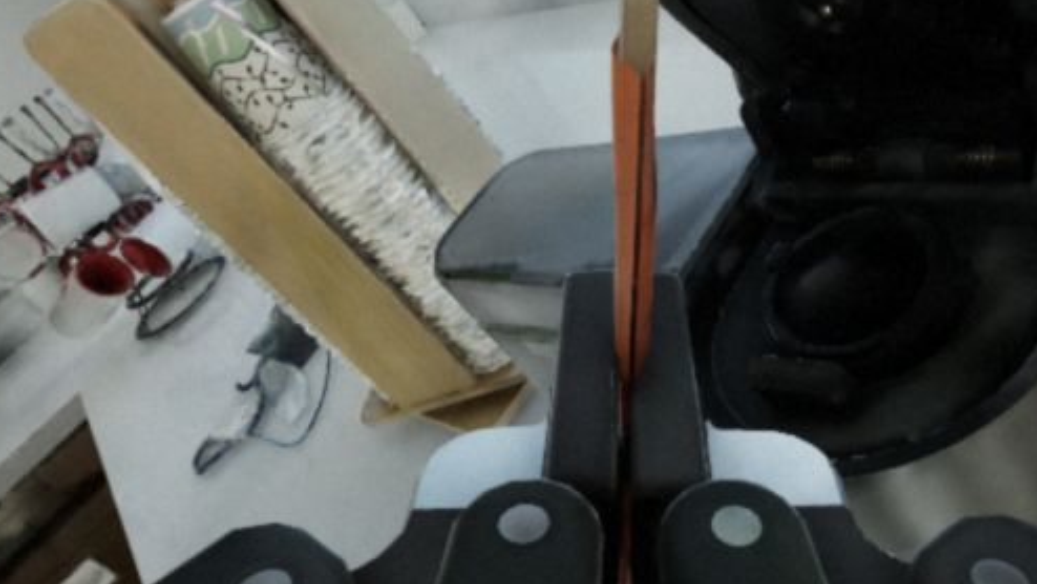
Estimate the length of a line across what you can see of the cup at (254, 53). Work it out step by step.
True size ≈ 7.1 cm
Endpoints: (212, 87), (289, 26)
Apparent size = √((289 - 212)² + (87 - 26)²) = 98 px
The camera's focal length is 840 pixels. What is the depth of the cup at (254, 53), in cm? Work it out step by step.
Distance from the camera = focal length · true size / apparent size = 840 · 7.1 / 98 = 60.9 cm
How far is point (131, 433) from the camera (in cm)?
118.0
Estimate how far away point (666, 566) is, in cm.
6.3
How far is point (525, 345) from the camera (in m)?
0.528
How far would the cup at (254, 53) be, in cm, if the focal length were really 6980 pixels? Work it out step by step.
Distance from the camera = focal length · true size / apparent size = 6980 · 7.1 / 98 = 505.7 cm
